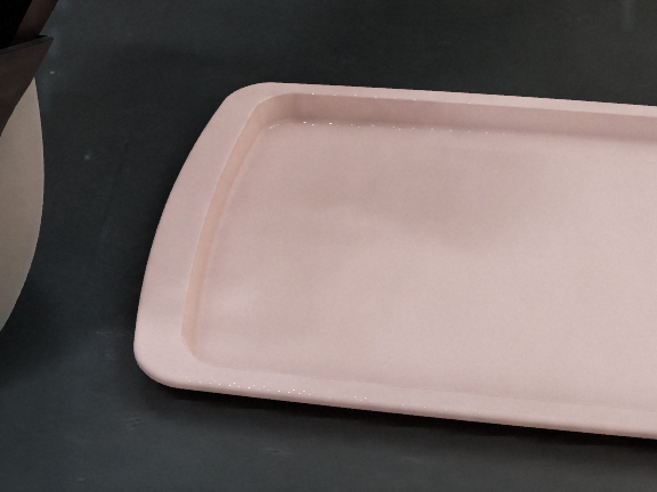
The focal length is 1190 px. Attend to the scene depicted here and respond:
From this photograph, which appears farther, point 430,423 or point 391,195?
point 391,195

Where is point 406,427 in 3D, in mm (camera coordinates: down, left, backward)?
(49, -21, -318)

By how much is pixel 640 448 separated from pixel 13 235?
0.564ft

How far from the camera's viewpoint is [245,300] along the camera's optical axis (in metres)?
0.352

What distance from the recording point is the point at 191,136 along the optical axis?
42.0 cm

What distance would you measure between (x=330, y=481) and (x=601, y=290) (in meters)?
0.106

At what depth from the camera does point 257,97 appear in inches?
16.40

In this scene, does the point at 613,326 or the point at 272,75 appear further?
the point at 272,75

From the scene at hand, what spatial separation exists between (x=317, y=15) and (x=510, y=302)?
0.601 feet

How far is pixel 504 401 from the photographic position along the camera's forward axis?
308 millimetres

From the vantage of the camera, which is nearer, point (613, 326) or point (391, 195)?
point (613, 326)

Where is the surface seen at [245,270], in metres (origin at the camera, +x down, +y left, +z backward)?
(0.007, 0.025, -0.361)

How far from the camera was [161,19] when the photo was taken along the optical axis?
48.2 centimetres

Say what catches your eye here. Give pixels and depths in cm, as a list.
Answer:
- pink tray [350, 265]: 36.3 cm

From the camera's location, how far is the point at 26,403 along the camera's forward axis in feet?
1.067

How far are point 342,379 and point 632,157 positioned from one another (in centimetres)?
15.0

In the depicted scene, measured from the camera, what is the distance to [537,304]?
35.0cm

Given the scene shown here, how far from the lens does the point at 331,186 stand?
39.3 centimetres
